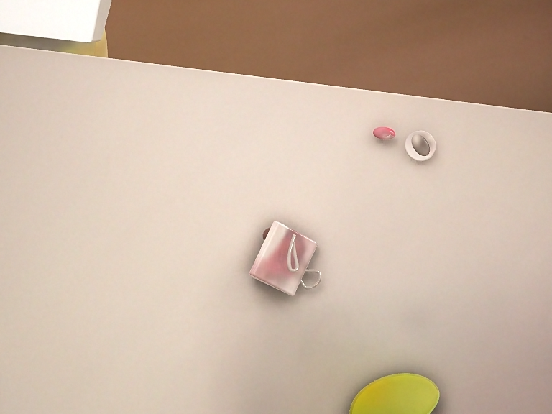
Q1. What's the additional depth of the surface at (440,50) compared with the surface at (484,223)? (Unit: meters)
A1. Approximately 0.67 metres.

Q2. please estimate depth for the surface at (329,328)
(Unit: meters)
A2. Approximately 0.78 metres.

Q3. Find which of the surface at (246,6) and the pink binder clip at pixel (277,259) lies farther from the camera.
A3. The surface at (246,6).

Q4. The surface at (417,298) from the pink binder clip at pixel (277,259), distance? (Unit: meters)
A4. Approximately 0.08 metres.

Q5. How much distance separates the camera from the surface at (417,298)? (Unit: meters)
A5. Approximately 0.78 metres.

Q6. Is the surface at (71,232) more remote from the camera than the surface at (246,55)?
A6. No.

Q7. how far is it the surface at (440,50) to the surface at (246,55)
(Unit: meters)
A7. Approximately 0.20 metres.

